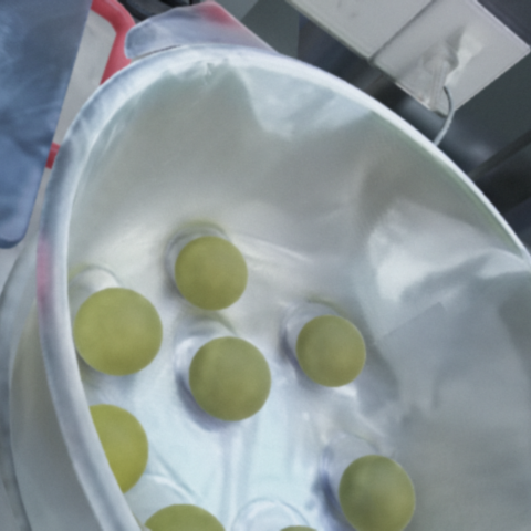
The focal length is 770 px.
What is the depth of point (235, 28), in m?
0.32
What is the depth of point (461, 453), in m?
0.36
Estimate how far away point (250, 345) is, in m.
0.32
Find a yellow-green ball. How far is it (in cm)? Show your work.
Pixel: (116, 336)
Endpoints: (73, 331), (162, 331)
Span in the image = 162 − 73 = 89 px
Actual span ≈ 3.3 cm
Distance = focal length × actual span ÷ span in the image = 770 × 3.3 ÷ 89 = 28.6 cm
